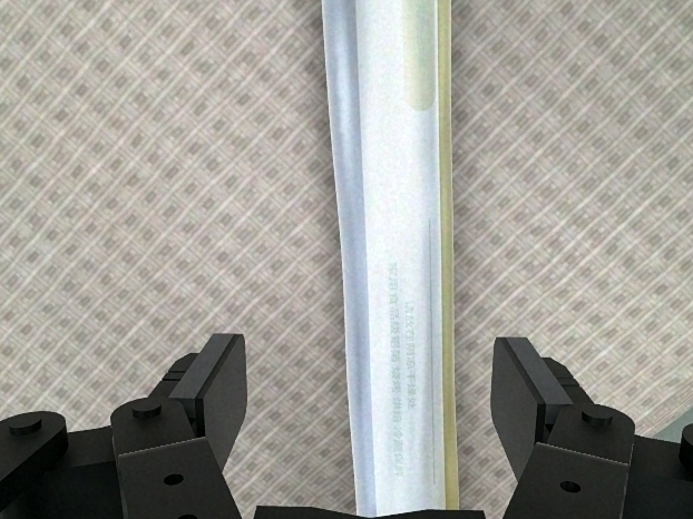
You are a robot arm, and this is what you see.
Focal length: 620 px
What is the true 3D distance from the surface at <415, 202> to the surface at <93, 437>?
A) 15.9 cm
B) 10.7 cm
C) 23.7 cm
D) 7.2 cm
B
Camera-to-surface at <415, 202> range?
A) 28.1 cm
B) 18.1 cm
B
Which is closer to the camera if you compare the surface at <93, 437> and the surface at <437, 250>?
A) the surface at <437, 250>
B) the surface at <93, 437>
B
